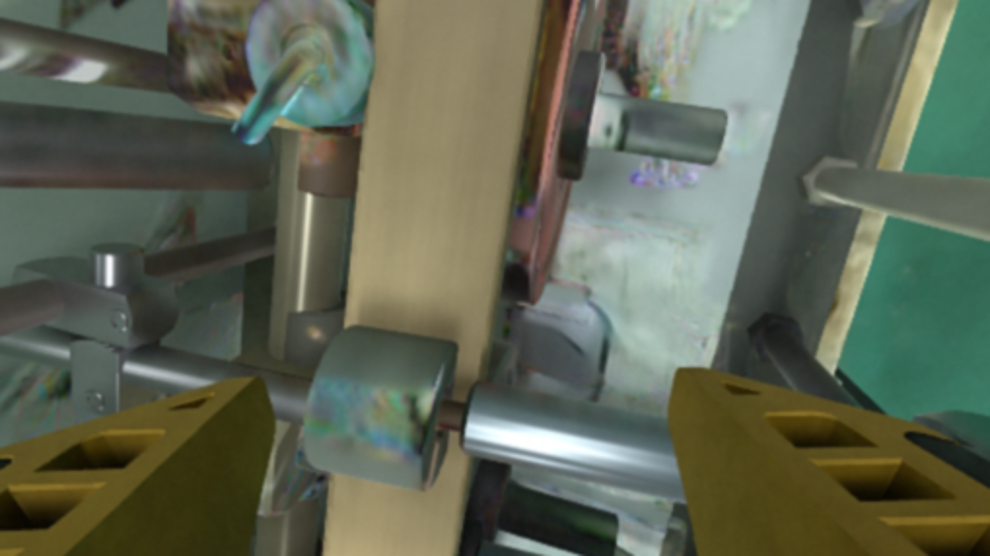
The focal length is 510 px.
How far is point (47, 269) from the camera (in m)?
0.281
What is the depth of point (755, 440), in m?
0.066
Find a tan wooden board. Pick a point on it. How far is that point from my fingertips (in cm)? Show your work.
Where the fingertips would meet: at (473, 389), depth ~ 9.6 cm
Tan wooden board: at (419, 224), depth ~ 17.9 cm
Forward = object depth - fingertip depth = 17.9 - 9.6 = 8.3 cm
Right of the fingertips ~ -2.3 cm
Down from the fingertips ~ -3.5 cm
Straight-line distance = sqrt(forward**2 + right**2 + down**2) = sqrt(8.3**2 + (-2.3)**2 + (-3.5)**2) = 9.3 cm
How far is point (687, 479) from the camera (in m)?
0.091
